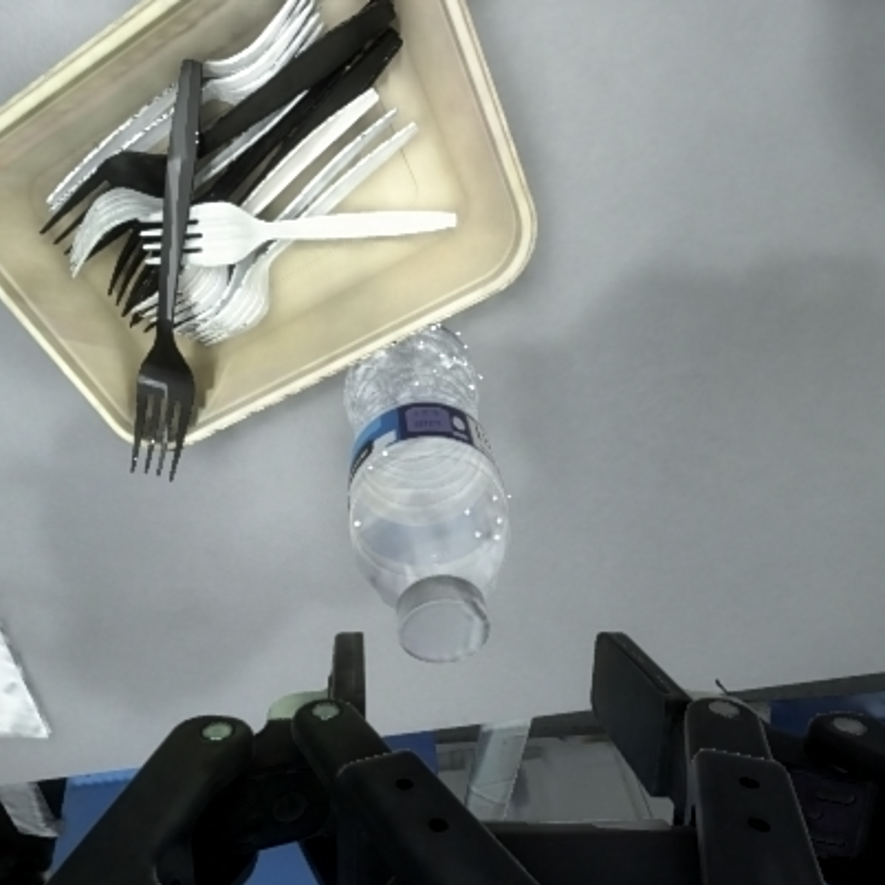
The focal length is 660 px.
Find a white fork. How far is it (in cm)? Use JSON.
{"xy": [225, 245], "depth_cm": 29.4}
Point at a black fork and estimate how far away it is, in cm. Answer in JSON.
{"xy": [166, 364], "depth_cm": 31.9}
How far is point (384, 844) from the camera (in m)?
0.083
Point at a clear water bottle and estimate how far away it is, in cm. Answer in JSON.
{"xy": [454, 505], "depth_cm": 22.1}
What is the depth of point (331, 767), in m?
0.101
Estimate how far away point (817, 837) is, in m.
0.113
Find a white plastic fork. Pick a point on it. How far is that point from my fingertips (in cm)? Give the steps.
Where the fingertips would meet: pixel (476, 661), depth: about 16.9 cm
White plastic fork: pixel (309, 192), depth: about 30.3 cm
Ahead = object depth - fingertip depth = 30.3 - 16.9 = 13.4 cm
Right of the fingertips: about -5.5 cm
Down from the fingertips: about -18.8 cm
Total distance = sqrt(ahead^2 + right^2 + down^2) = sqrt(13.4^2 + (-5.5)^2 + (-18.8)^2) = 23.7 cm
